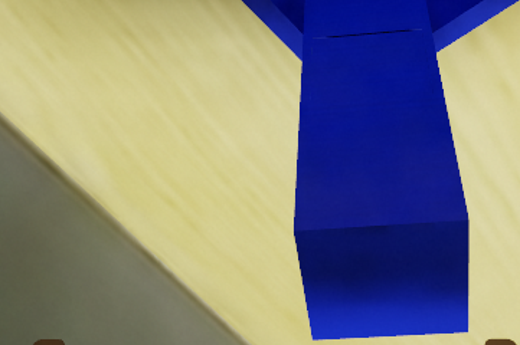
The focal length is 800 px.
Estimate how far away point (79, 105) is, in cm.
28.3
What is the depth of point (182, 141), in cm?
29.2
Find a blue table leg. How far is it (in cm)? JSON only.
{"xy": [391, 191], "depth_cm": 14.1}
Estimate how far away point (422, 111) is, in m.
0.158
